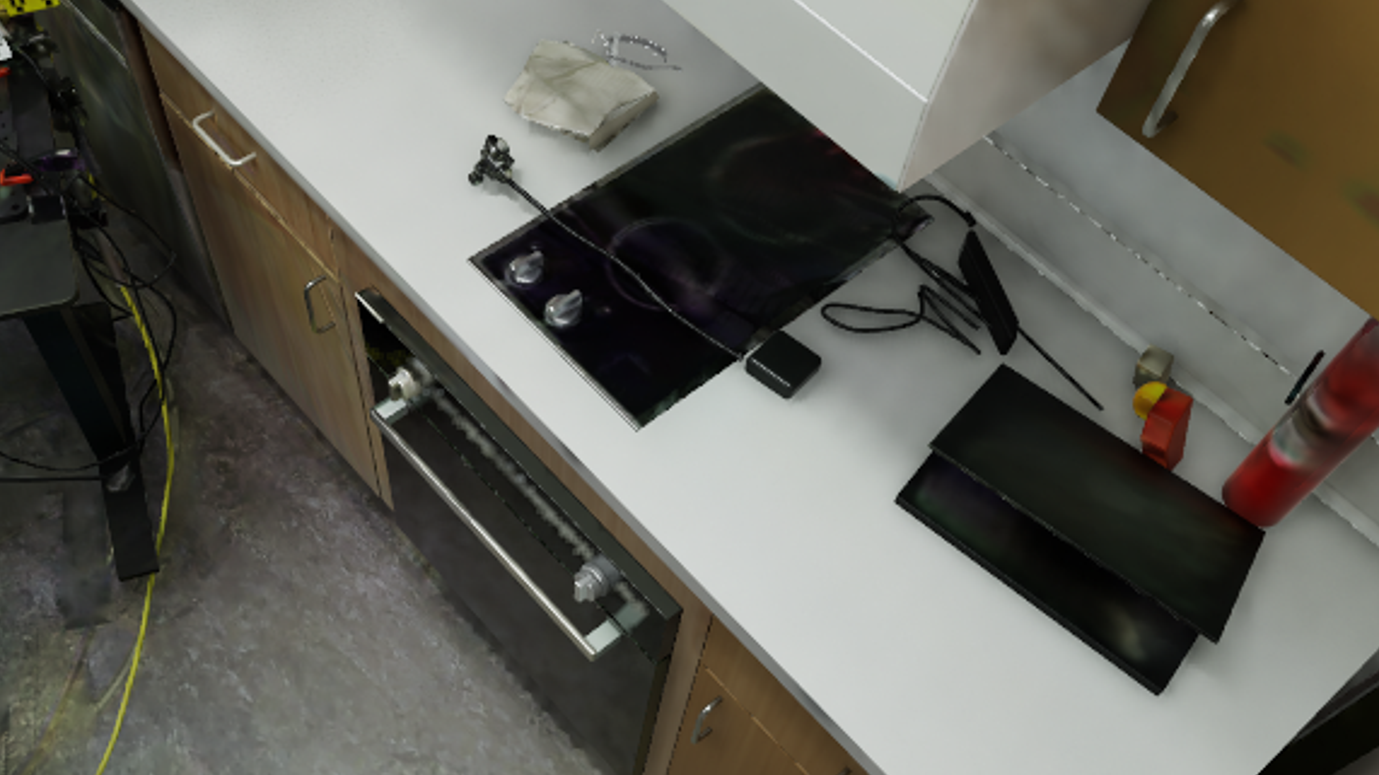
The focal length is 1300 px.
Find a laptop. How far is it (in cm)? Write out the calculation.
Pixel: (1056, 505)
Opposite edges: (939, 433), (1226, 624)
Size in the image = sqrt((1226 - 939)^2 + (624 - 433)^2) = 345 px
True size ≈ 33.0 cm
Distance from the camera = focal length * true size / size in the image = 1300 * 33.0 / 345 = 124.3 cm
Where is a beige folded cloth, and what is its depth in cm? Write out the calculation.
Pixel: (592, 117)
Opposite edges: (524, 68), (632, 122)
Size in the image = sqrt((632 - 524)^2 + (122 - 68)^2) = 121 px
True size ≈ 16.0 cm
Distance from the camera = focal length * true size / size in the image = 1300 * 16.0 / 121 = 171.9 cm
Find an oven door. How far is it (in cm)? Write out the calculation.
Pixel: (575, 638)
Opposite edges: (371, 408), (652, 726)
Size in the image = sqrt((652 - 371)^2 + (726 - 408)^2) = 424 px
True size ≈ 57.0 cm
Distance from the camera = focal length * true size / size in the image = 1300 * 57.0 / 424 = 174.8 cm
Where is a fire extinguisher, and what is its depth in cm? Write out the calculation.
Pixel: (1327, 430)
Opposite edges: (1289, 391), (1349, 454)
Size in the image = sqrt((1349 - 1289)^2 + (454 - 391)^2) = 87 px
True size ≈ 8.8 cm
Distance from the camera = focal length * true size / size in the image = 1300 * 8.8 / 87 = 131.5 cm
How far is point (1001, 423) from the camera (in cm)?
138.0
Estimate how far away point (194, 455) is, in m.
2.409
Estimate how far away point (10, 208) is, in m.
1.655
